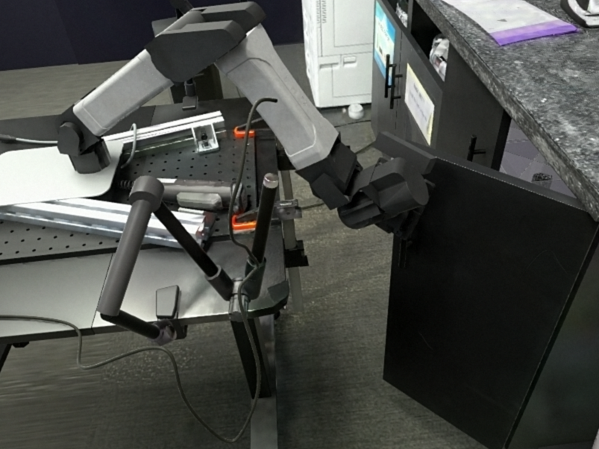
> How much farther off is the cabinet door seen at (489, 342) than the spot at (572, 187)? Roughly is fine.
About 0.26 m.
> What depth would a depth sensor at the camera report for the spot at (192, 110)? Roughly is fine.
About 1.08 m.
> Depth check: which is nearer the camera, the spot at (405, 413) or the spot at (477, 9)?
The spot at (477, 9).
> Depth-wise, the spot at (401, 274) or the spot at (524, 186): which comes first?
The spot at (524, 186).
> i need the depth for the spot at (430, 135)
Roughly is fine.
About 1.37 m.
> Measure how far the cabinet door seen at (489, 342) and the spot at (405, 413) are from each other. Roughly is fine.
About 0.48 m.
> how far apart the spot at (477, 9) and the spot at (192, 110)
Roughly is fine.
About 0.68 m.
